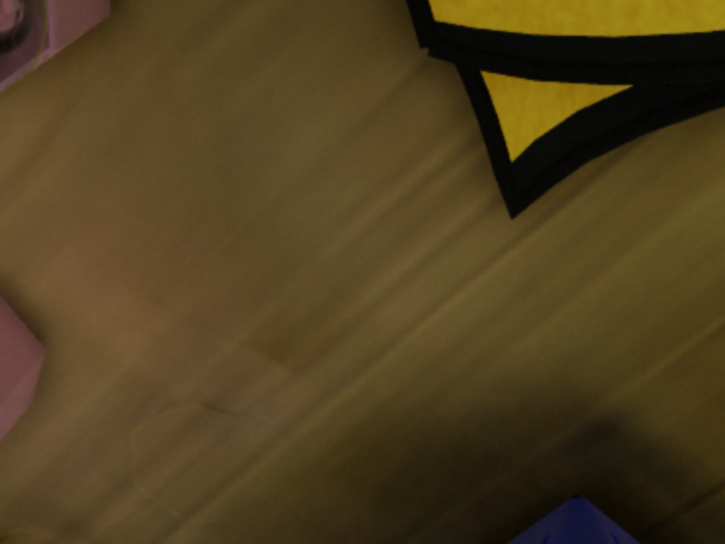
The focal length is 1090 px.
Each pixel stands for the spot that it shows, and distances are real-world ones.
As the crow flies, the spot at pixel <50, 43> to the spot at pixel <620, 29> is 5.3 in.
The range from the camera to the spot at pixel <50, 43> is 10.0 in.
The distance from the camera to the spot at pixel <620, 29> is 10.2 in.
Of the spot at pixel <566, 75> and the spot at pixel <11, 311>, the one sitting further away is the spot at pixel <11, 311>.
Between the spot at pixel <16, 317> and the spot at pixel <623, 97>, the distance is 7.4 in.
